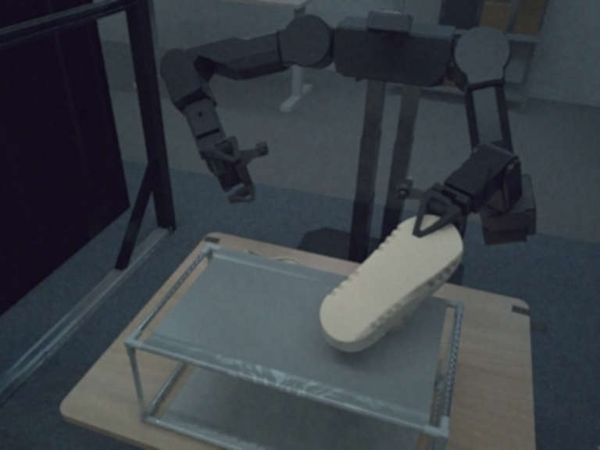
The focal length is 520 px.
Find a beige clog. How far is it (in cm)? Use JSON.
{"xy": [373, 299], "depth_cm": 73.5}
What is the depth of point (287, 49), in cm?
124.6
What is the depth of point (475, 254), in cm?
236.6
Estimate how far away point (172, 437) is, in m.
0.868
